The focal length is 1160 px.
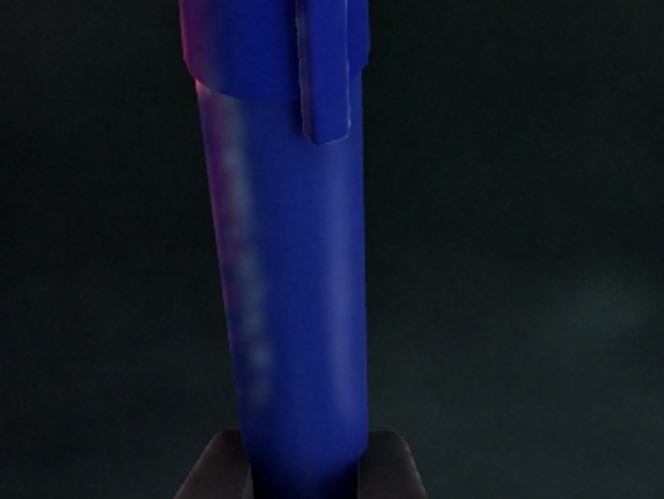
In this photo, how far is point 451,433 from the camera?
6.00 inches

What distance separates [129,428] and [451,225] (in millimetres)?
54

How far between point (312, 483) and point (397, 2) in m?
0.050

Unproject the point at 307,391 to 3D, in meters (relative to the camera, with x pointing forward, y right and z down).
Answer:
(0.079, -0.002, 0.010)

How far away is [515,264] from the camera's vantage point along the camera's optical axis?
134 millimetres

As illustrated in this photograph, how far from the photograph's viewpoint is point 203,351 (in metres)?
0.145

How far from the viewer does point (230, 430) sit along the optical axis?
0.092 m

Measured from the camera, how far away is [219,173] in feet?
0.229

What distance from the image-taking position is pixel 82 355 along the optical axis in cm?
14.6

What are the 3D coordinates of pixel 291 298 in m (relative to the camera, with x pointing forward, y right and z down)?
(0.074, -0.003, 0.003)

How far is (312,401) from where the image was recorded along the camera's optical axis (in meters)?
0.080

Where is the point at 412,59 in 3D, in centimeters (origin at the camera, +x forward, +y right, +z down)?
(11.7, 0.8, -1.9)

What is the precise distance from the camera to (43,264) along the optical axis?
137mm

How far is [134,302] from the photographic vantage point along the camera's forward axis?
0.459 ft
